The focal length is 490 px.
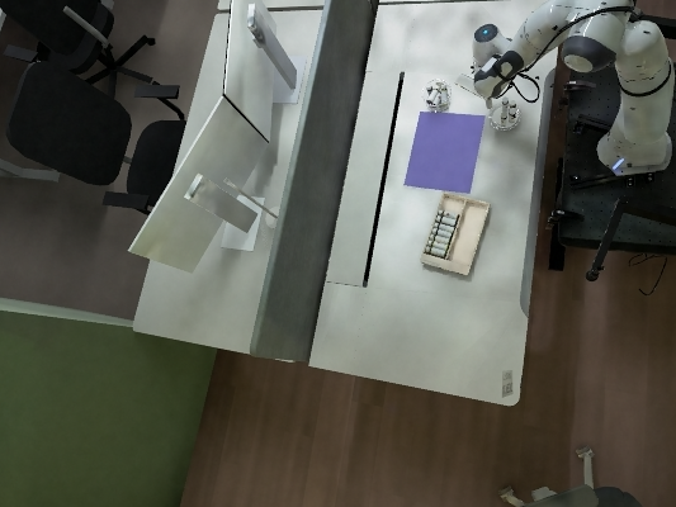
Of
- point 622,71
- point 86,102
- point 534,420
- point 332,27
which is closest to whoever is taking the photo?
point 622,71

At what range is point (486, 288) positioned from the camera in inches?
69.21

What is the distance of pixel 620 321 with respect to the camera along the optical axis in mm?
2241

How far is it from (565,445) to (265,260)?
5.154 ft

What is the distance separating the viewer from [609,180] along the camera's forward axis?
164.4 cm

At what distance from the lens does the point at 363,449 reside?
2447mm

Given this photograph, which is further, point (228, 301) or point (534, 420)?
point (534, 420)

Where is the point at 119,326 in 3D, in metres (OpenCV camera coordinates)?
(-0.910, 0.305, 2.083)

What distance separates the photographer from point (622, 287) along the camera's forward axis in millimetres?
2274

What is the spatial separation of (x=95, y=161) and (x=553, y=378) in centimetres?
244.5

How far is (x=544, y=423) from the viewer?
7.332 ft

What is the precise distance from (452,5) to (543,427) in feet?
6.28

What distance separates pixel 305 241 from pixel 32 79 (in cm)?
145.9

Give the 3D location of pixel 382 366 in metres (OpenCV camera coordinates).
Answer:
(0.164, 0.416, 1.801)

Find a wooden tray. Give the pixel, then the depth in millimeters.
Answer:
(458,263), 1807 millimeters

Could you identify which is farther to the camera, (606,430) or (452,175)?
(606,430)

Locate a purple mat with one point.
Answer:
[444,146]

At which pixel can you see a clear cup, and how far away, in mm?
[434, 83], 1948 mm

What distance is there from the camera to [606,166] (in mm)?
1685

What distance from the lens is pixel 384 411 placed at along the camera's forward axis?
2.46 m
